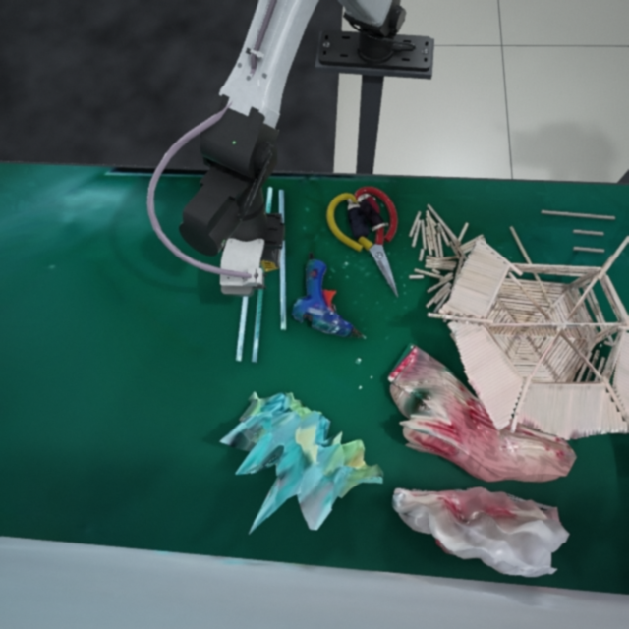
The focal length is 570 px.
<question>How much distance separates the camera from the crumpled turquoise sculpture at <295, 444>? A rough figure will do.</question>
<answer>0.77 m</answer>
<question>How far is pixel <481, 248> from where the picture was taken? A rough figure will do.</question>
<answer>0.80 m</answer>
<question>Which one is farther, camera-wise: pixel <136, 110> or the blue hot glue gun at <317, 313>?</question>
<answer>pixel <136, 110></answer>
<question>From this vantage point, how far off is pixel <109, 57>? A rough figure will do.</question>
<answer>2.00 m</answer>
